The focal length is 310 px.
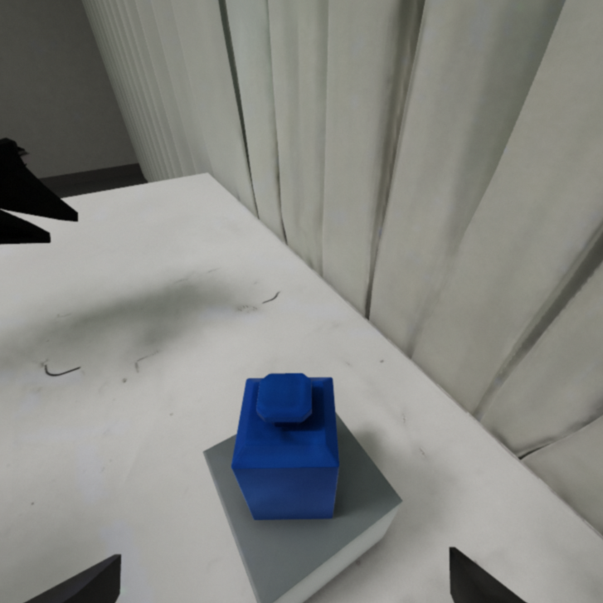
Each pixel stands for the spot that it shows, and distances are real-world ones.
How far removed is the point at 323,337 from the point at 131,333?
247mm

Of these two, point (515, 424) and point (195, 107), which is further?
point (195, 107)

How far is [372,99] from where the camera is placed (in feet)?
0.979

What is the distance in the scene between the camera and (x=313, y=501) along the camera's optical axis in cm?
14.8

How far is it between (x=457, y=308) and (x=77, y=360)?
42.2cm

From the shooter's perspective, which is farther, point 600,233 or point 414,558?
point 414,558

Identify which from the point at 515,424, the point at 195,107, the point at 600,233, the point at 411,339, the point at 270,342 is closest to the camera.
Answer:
the point at 600,233

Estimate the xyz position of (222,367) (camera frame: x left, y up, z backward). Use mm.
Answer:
(90, -79, -358)

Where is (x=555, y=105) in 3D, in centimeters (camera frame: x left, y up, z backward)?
(-14.3, 10.8, -17.9)

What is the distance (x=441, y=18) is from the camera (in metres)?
0.225

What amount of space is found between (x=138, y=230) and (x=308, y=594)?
638 millimetres

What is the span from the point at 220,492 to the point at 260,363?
0.185 m

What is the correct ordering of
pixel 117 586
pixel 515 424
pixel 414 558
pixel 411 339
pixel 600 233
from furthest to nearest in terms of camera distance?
pixel 411 339 > pixel 515 424 > pixel 414 558 > pixel 600 233 > pixel 117 586

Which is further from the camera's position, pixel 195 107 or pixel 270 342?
pixel 195 107

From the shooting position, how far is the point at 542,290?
212 millimetres

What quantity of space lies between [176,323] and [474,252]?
355 millimetres

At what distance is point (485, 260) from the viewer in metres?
0.242

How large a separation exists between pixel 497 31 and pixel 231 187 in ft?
2.116

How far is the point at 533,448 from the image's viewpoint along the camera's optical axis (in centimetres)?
25.3

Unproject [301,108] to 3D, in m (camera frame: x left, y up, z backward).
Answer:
(-0.001, 0.239, -0.413)

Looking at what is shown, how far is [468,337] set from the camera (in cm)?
27.7

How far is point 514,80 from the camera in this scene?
207mm

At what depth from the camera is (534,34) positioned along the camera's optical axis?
0.634 feet
